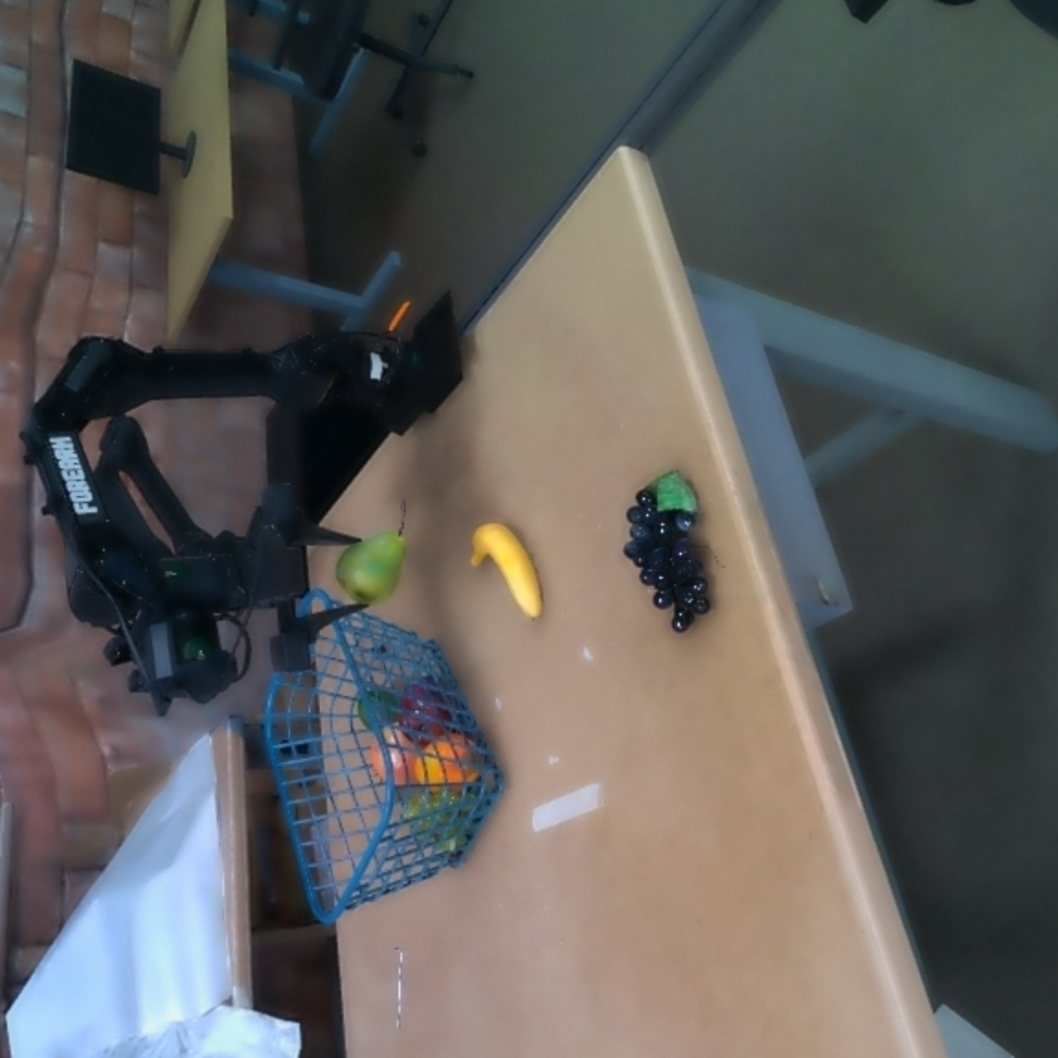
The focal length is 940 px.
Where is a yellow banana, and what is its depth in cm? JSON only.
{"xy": [491, 539], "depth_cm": 107.0}
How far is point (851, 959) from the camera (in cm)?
66.3
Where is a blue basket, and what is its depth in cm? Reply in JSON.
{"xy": [390, 792], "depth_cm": 91.4}
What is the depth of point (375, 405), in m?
1.20
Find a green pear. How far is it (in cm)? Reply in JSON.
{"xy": [373, 574], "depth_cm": 94.6}
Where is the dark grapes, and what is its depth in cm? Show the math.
Position in the image: (654, 515)
Edges: (641, 488), (704, 614)
Size in the image = sqrt((704 - 641)**2 + (614 - 488)**2) = 141 px
True size ~ 12.6 cm
Distance = focal length * true size / size in the image = 940 * 12.6 / 141 = 84.0 cm
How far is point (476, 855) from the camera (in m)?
1.08
